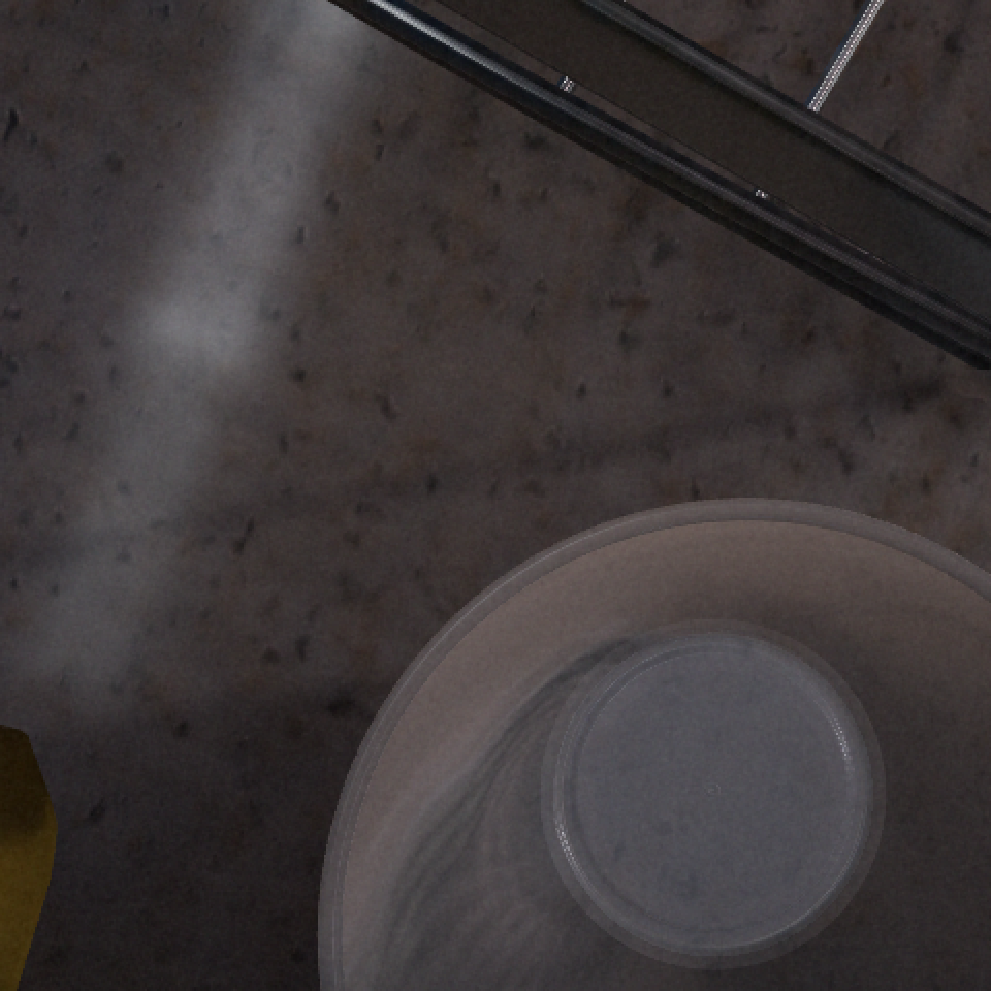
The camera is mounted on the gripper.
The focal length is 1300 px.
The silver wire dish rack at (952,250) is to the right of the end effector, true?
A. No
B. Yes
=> B
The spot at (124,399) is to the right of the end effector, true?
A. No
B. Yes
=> A
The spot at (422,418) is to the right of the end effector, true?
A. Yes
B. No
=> B
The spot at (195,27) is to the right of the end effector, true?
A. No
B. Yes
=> A
